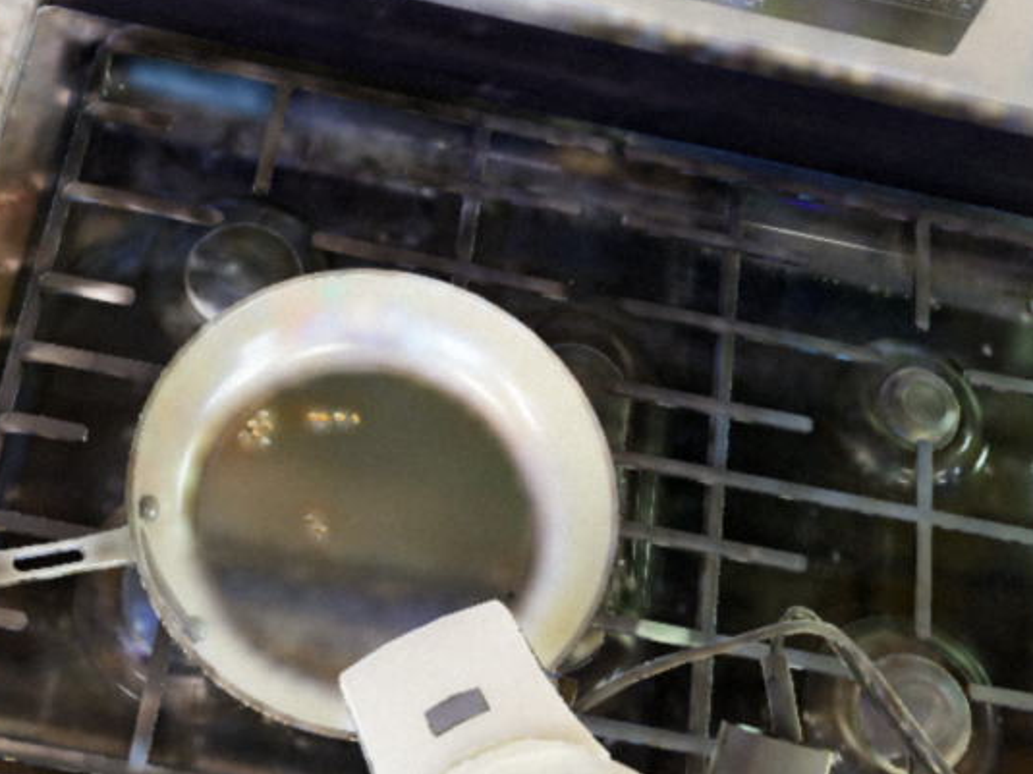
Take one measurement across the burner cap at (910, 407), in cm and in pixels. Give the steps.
Actual span ~ 5.2 cm
Opposite edges: (880, 407), (957, 407)
Span in pixels = 957 - 880 = 77 px
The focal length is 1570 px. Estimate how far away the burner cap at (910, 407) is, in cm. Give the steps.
Depth = focal length * actual span / span in pixels = 1570 * 5.2 / 77 = 106.0 cm
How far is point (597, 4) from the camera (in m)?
0.913
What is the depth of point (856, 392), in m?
1.022
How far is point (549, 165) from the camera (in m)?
1.049
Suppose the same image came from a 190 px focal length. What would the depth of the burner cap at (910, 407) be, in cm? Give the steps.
Depth = focal length * actual span / span in pixels = 190 * 5.2 / 77 = 12.8 cm
